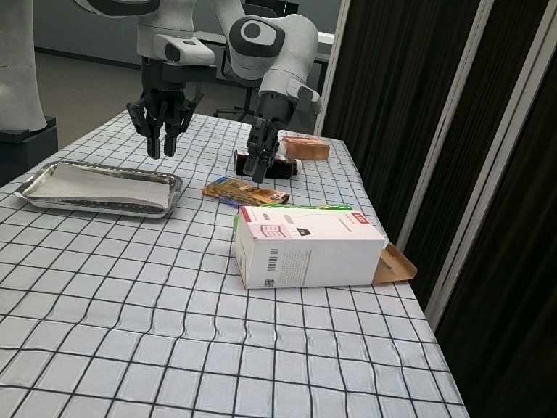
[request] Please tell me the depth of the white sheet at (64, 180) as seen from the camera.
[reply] about 779 mm
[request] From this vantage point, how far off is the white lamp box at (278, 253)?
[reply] about 568 mm
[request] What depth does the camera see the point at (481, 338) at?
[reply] about 1017 mm
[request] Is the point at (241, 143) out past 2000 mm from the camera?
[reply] nope
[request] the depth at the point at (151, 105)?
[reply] about 700 mm
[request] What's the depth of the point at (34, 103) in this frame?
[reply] about 966 mm
